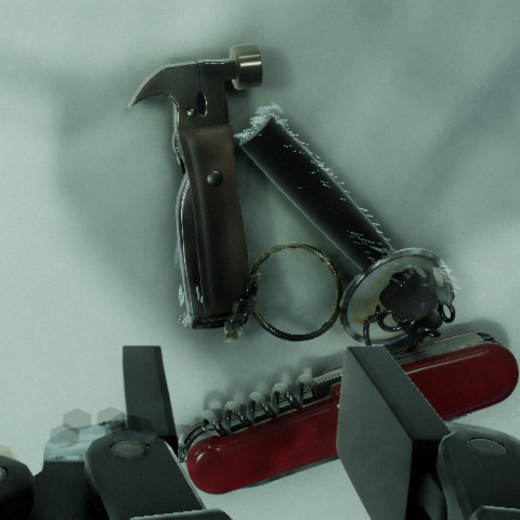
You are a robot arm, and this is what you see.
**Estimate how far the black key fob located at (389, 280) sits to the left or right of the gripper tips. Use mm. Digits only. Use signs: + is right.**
48

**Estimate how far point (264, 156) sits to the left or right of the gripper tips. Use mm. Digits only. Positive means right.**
14

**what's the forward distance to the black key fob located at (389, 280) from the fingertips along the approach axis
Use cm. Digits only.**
7.2

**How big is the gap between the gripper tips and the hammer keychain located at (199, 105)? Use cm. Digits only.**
8.4

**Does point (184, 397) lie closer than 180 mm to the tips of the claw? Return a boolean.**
true

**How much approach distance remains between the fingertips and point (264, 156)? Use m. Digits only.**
0.071

